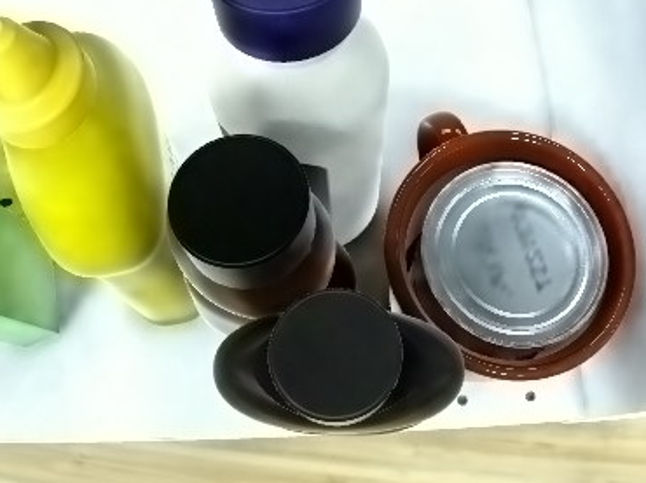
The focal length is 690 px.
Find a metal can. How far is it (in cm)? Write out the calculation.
Pixel: (512, 293)
Edges: (421, 231), (603, 292)
Span in the image = √((603 − 421)² + (292 − 231)²) = 192 px
True span ≈ 6.9 cm
Distance = focal length × true span / span in the image = 690 × 6.9 / 192 = 24.8 cm
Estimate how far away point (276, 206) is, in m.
0.169
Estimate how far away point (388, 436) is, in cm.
34.2
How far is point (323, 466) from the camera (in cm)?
33.9
